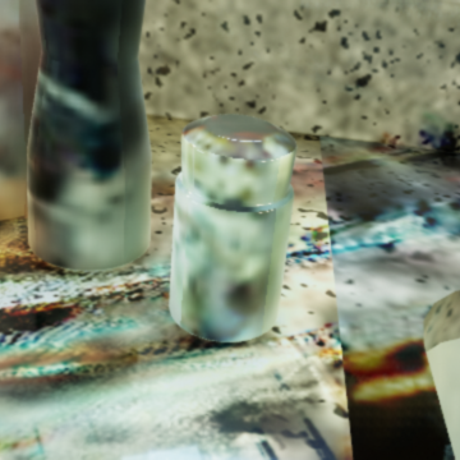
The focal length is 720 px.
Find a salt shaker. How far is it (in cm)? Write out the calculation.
Position in the image: (238, 203)
Edge pixels: (224, 342), (239, 115)
Size in the image = √((239 - 224)² + (342 - 115)²) = 227 px
Physical size ≈ 8.6 cm
Depth = focal length × physical size / size in the image = 720 × 8.6 / 227 = 27.3 cm
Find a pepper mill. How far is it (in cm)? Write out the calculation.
Position in the image: (74, 228)
Edge pixels: (29, 135), (149, 135)
Size in the image = 149 - 29 = 120 px
Physical size ≈ 4.8 cm
Depth = focal length × physical size / size in the image = 720 × 4.8 / 120 = 28.8 cm
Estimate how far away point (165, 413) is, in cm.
24.1
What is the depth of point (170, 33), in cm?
45.9
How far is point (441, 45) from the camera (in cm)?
46.4
